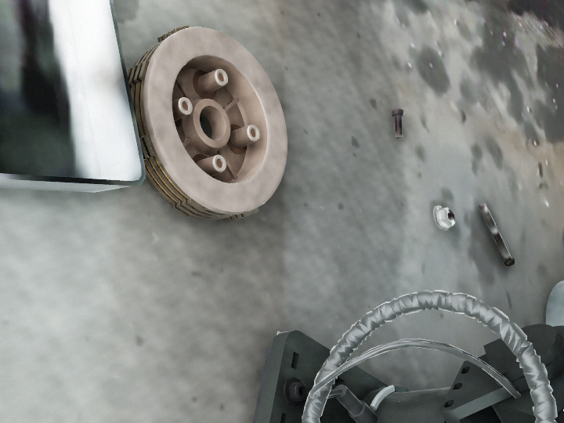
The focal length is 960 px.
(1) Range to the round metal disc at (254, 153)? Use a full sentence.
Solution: The depth of the round metal disc at (254, 153) is 550 mm.
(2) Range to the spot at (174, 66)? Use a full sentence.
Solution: The depth of the spot at (174, 66) is 504 mm.
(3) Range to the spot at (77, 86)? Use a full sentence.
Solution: The depth of the spot at (77, 86) is 479 mm.
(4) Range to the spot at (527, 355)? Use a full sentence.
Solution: The depth of the spot at (527, 355) is 448 mm.
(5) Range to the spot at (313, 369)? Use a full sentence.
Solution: The depth of the spot at (313, 369) is 533 mm.
